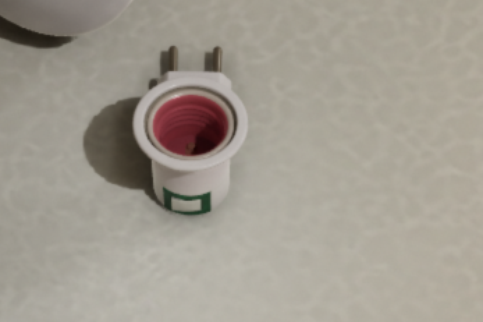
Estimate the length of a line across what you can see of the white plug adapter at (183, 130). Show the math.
Actual size: about 4.6 cm
Edge pixels: (140, 147), (244, 108)
Size in pixels = sqrt((244 - 140)^2 + (147 - 108)^2) = 111 px
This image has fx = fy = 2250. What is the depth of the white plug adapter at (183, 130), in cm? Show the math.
Depth = focal length * actual size / size in pixels = 2250 * 4.6 / 111 = 93.2 cm
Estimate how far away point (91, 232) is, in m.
0.943
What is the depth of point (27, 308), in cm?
92.2
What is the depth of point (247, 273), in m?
0.931
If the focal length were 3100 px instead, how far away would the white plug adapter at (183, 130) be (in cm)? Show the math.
Depth = focal length * actual size / size in pixels = 3100 * 4.6 / 111 = 128.5 cm
